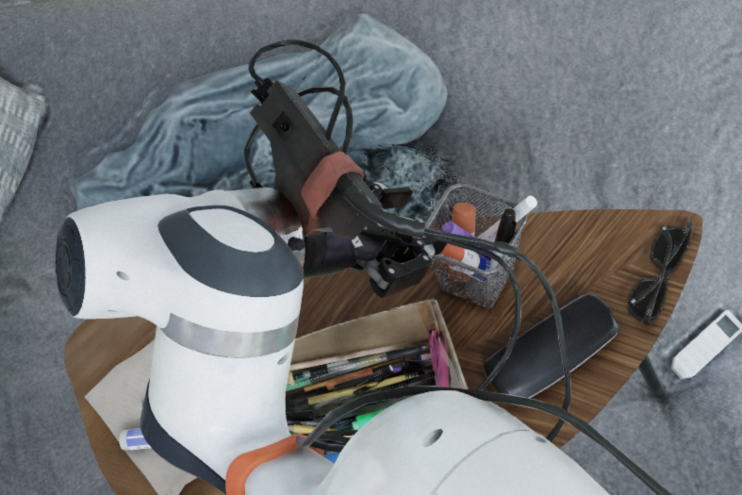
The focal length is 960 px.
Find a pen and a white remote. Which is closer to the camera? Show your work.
Pen: pixel (402, 352), depth ~ 104.2 cm
White remote: pixel (713, 334), depth ~ 158.0 cm
Compare the depths: 104.2 < 158.0
Closer to the camera: pen
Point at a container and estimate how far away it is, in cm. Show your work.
Pixel: (472, 295)
Endpoints: (435, 276), (503, 288)
Size in pixels = sqrt((503 - 435)**2 + (288 - 276)**2) = 69 px
Physical size ~ 8.2 cm
Depth = focal length * physical size / size in pixels = 960 * 8.2 / 69 = 114.1 cm
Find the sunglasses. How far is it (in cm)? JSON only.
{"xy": [651, 289], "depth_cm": 108.4}
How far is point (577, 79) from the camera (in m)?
1.828
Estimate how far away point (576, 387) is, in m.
1.062
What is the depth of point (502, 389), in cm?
103.5
